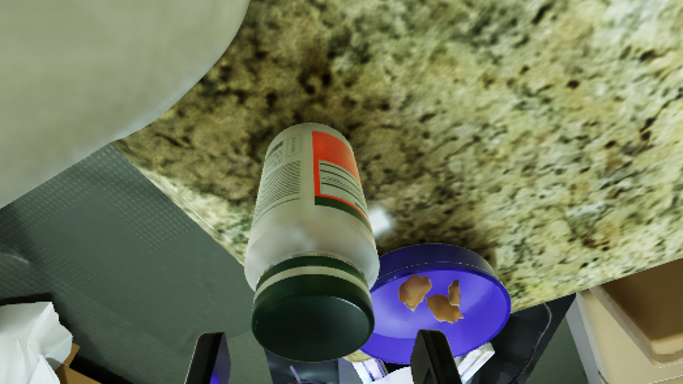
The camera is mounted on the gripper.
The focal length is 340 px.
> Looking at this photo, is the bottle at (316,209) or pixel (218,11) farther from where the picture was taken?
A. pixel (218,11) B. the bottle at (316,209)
B
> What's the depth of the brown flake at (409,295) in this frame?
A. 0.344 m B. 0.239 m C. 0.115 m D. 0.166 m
B
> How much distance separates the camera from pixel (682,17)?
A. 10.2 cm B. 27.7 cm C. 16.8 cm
C
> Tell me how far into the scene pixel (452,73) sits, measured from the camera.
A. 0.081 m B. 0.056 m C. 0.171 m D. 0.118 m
C
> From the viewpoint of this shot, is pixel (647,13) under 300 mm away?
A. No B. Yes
B
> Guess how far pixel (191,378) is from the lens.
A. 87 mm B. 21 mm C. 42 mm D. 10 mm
A
